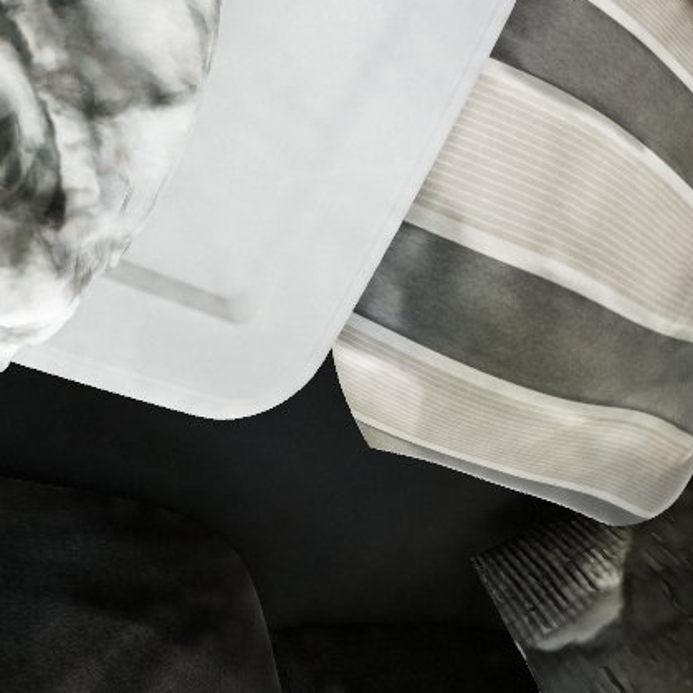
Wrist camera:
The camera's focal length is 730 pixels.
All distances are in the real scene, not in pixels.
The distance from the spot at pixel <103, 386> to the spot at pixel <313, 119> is 155 mm.
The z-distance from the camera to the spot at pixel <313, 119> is 316 mm.
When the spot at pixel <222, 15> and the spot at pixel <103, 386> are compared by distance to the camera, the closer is the spot at pixel <222, 15>.
